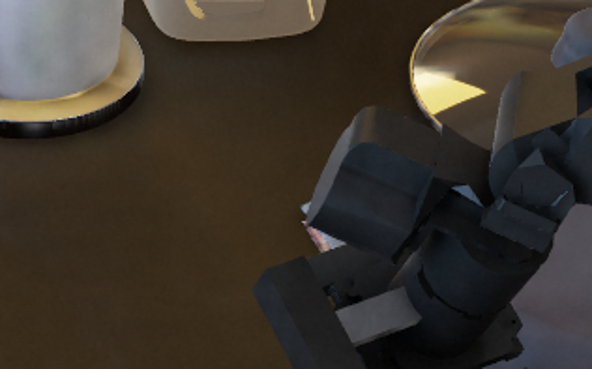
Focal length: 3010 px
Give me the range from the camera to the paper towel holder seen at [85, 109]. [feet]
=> Roughly 6.9 feet.
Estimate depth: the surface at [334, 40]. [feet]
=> 7.3 feet from the camera.
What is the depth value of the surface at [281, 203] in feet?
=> 6.7 feet.
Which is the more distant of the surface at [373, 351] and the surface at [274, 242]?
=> The surface at [274, 242] is deeper.
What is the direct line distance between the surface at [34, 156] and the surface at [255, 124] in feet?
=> Just about 0.5 feet.
